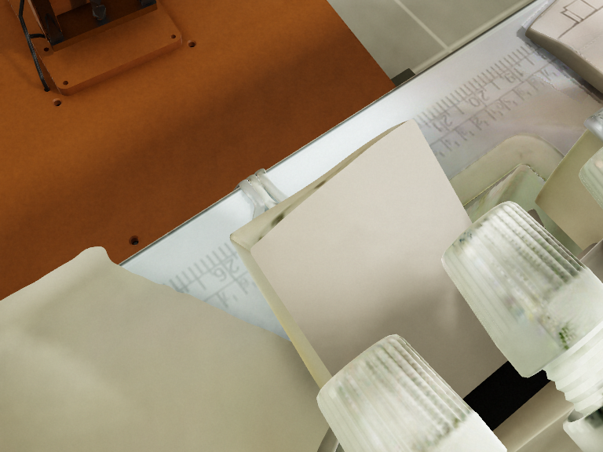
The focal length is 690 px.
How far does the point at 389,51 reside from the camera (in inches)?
51.98

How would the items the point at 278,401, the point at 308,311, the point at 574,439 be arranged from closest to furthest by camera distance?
the point at 574,439 < the point at 308,311 < the point at 278,401

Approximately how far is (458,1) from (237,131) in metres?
0.735

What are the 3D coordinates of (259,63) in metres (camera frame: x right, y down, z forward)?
(-0.055, -0.211, 0.901)

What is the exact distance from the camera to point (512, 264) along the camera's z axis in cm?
10.6

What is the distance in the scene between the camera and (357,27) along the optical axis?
52.86 inches

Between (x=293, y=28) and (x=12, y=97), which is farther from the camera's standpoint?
(x=293, y=28)

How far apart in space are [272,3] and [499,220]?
0.893 metres

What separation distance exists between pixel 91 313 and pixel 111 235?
1.711ft

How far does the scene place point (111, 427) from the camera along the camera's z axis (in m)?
0.263

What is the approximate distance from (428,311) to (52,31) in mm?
718

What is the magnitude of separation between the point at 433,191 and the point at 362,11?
1.188 m

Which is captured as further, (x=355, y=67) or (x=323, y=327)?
(x=355, y=67)

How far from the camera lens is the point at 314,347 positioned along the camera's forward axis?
22.9 centimetres

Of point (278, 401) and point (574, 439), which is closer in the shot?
point (574, 439)

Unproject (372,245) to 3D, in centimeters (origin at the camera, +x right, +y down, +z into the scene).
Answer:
(2.4, 0.7, 23.8)

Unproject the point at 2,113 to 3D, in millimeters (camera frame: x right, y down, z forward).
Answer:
(-367, -138, 852)

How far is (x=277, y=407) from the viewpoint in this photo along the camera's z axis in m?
0.269

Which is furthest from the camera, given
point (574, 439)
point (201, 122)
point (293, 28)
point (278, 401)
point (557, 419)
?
point (293, 28)

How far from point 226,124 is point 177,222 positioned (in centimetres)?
14.5

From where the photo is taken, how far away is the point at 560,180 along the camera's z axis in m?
0.269

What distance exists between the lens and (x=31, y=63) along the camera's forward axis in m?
0.886

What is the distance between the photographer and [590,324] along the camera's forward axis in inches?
3.99
